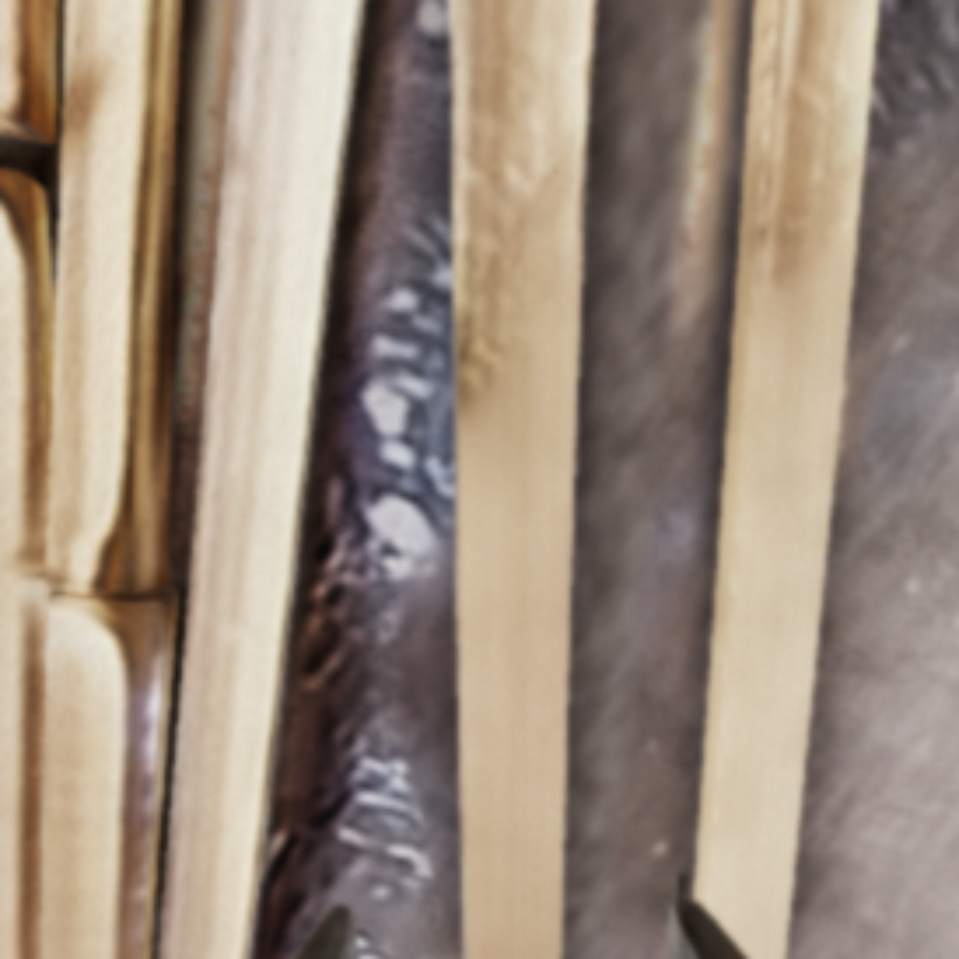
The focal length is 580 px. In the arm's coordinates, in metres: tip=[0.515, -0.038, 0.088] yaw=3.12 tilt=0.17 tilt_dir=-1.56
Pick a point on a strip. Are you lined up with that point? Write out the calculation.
Strip: pixel (530, 26)
Going straight down, the gripper lands at: (507, 760)
Error right in the image ≈ 0.005 m
Error up in the image ≈ 0.152 m
Image right, in the arm's axes = (cos(yaw), sin(yaw)) = (cos(3.12), sin(3.12)) = (-1.000, 0.022)
Image up, in the arm's axes = (-sin(yaw), cos(yaw)) = (-0.022, -1.000)
Move = error right · image right + error up · image up = 0.005 · (-1.000, 0.022) + 0.152 · (-0.022, -1.000) = (-0.008, -0.152) m
New position = tip + move = (0.515, -0.038) + (-0.008, -0.152) = (0.507, -0.190) m
Distance to move = √((-0.008)² + (-0.152)²) = 0.152 m
Lined up (within 0.02 m)? 0.152 ≥ 0.02, so no
